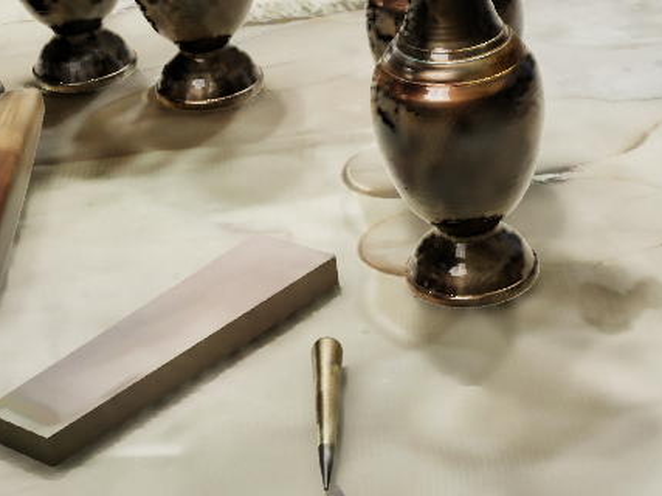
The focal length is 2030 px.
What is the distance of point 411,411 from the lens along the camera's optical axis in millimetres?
1076

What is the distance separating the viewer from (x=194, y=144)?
138.7 cm

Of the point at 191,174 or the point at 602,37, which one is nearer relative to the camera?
the point at 191,174

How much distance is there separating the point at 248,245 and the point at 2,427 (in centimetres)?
20.7

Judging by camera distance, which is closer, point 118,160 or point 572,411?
point 572,411

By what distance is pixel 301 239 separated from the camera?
125.4cm

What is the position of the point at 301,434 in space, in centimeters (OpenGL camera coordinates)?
(-1.5, -9.8, -106.9)

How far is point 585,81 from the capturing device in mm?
1410

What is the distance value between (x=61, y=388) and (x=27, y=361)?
7.3 centimetres

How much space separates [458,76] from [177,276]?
24.0cm

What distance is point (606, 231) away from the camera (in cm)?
122.3

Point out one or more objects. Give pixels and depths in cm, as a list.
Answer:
- pink block (199, 341): 112.3 cm

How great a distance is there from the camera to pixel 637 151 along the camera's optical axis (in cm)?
130.9

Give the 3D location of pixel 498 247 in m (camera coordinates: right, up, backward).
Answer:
(0.096, 0.000, -1.163)

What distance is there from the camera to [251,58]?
1.460 meters

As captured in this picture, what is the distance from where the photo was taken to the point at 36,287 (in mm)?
1238

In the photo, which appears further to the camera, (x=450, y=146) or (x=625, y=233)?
(x=625, y=233)

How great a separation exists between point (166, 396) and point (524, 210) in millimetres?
274
